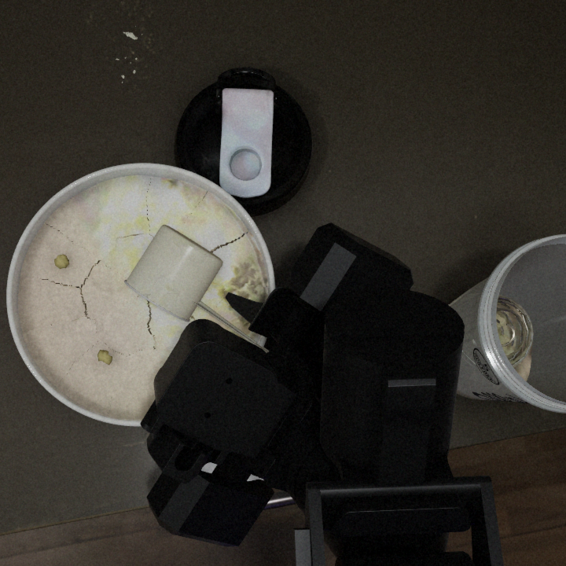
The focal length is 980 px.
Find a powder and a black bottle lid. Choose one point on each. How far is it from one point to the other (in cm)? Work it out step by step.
Powder: pixel (130, 215), depth ≈ 62.5 cm
Black bottle lid: pixel (263, 137), depth ≈ 64.3 cm
Offset across the image ≈ 10.0 cm
Depth offset = 64.3 - 62.5 = 1.8 cm
Distance = √(offset across the image² + depth offset²) = √(10.0² + 1.8²) = 10.2 cm
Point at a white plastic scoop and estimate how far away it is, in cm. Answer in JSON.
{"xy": [170, 262], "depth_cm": 58.7}
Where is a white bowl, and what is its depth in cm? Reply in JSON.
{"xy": [13, 280], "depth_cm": 60.4}
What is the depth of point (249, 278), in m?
0.614
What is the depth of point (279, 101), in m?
0.671
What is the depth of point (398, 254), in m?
0.686
